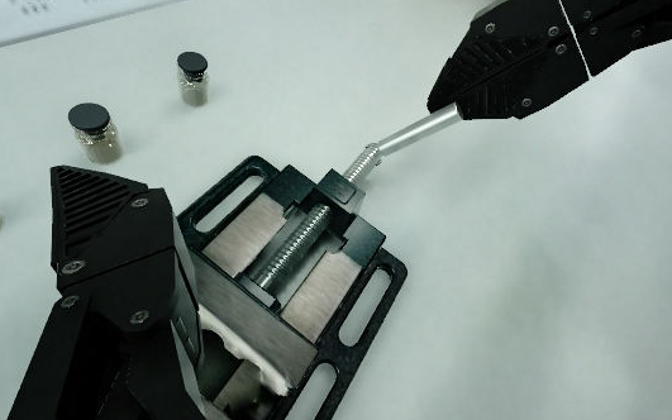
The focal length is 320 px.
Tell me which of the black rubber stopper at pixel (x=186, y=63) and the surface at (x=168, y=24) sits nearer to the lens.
The black rubber stopper at pixel (x=186, y=63), by the look of it.
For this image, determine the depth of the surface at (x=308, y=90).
About 286 mm.
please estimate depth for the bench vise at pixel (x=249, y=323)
The depth is 138 mm.
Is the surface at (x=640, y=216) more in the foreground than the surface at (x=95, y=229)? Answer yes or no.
No.
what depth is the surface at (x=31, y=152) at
About 188 mm from the camera.
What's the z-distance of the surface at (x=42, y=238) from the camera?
About 168 mm from the camera.
